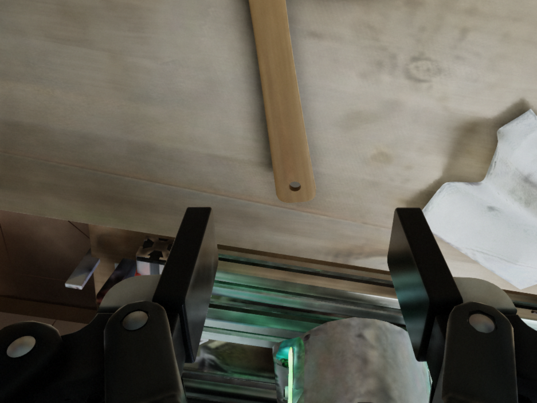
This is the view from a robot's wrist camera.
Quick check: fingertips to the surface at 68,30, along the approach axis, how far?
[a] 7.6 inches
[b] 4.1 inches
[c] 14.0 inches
[a] 7.6 inches
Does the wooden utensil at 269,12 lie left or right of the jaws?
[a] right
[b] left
[b] left
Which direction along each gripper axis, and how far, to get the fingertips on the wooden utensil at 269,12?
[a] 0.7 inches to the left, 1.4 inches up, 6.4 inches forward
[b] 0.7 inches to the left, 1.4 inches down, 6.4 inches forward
[a] 0.7 inches to the left, 1.4 inches up, 6.4 inches forward
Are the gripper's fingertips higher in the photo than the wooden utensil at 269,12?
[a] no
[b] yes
[a] no
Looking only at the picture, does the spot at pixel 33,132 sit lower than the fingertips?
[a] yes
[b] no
[b] no
